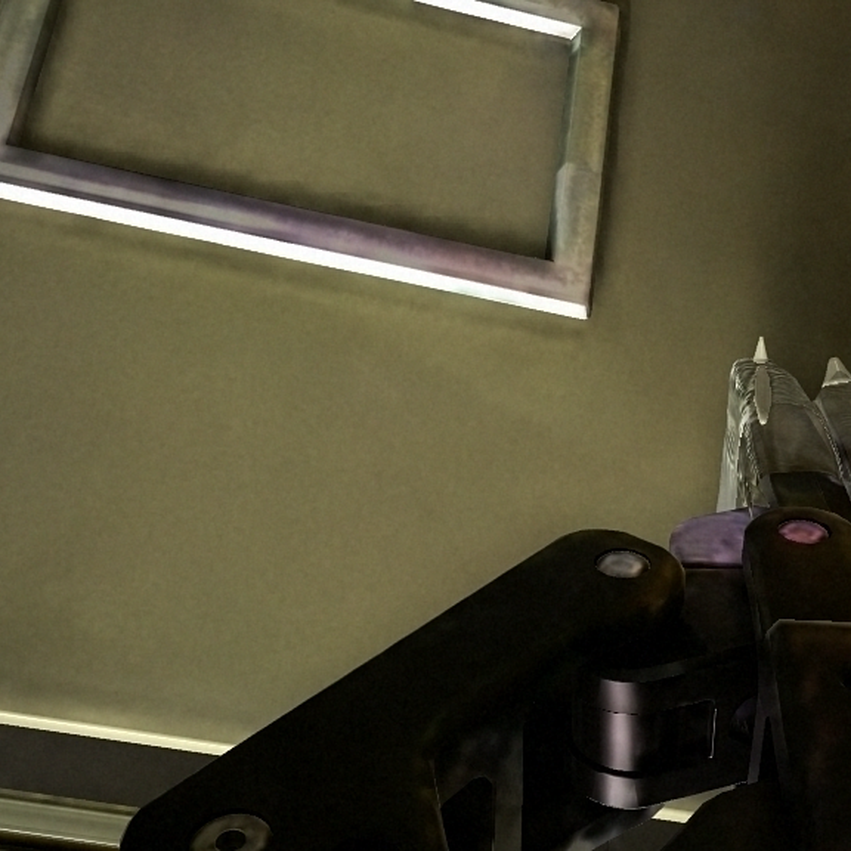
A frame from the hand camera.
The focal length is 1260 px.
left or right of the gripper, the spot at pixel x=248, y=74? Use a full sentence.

With respect to the fingers, the spot at pixel x=248, y=74 is located on the left.

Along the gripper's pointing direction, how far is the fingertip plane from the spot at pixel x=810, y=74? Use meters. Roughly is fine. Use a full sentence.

The fingertips would draw level with the spot at pixel x=810, y=74 after a forward move of 0.06 m.

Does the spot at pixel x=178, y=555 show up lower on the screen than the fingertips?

Yes.

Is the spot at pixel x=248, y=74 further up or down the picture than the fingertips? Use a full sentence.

The spot at pixel x=248, y=74 is further up in the picture.

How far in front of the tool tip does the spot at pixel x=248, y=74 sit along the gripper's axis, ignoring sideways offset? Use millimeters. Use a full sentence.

Depth-wise, along the approach, the spot at pixel x=248, y=74 lies in front of the fingers by 30 mm.

